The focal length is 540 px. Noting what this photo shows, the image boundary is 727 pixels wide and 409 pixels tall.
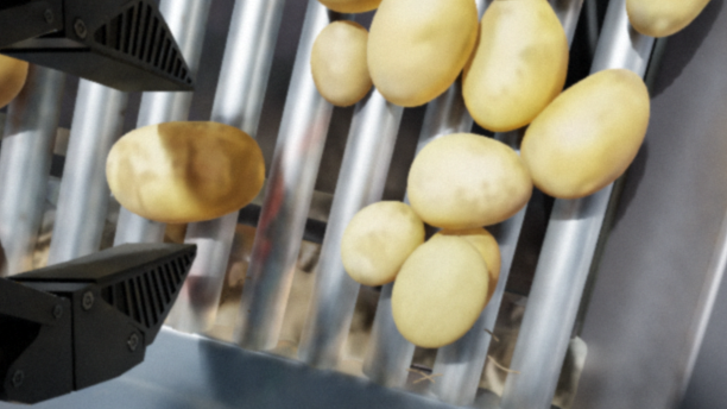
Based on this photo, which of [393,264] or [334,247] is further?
[334,247]

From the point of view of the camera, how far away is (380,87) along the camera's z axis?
19.9cm

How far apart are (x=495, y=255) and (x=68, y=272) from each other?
0.148 m

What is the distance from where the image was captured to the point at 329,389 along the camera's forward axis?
9.32 inches

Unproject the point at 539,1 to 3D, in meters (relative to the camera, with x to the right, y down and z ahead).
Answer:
(0.065, -0.075, 0.199)

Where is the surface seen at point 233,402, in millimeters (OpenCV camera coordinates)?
(-58, 89, 240)

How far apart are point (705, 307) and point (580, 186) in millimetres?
55

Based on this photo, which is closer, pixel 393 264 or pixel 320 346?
pixel 393 264

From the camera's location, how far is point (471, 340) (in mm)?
230

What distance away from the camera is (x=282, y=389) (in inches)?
9.38

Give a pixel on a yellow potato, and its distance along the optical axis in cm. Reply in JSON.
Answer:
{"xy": [217, 164], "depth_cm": 20.2}

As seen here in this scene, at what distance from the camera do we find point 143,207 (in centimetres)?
21.2

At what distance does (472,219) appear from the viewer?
19.7 centimetres

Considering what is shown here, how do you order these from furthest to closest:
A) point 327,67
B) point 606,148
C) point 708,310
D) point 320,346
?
point 320,346
point 327,67
point 606,148
point 708,310

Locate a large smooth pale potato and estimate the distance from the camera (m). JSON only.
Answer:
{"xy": [423, 45], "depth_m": 0.184}

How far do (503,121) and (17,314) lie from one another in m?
0.164

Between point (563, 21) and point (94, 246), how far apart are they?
9.00 inches

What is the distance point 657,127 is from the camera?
22.8cm

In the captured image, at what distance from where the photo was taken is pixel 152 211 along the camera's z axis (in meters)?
0.212
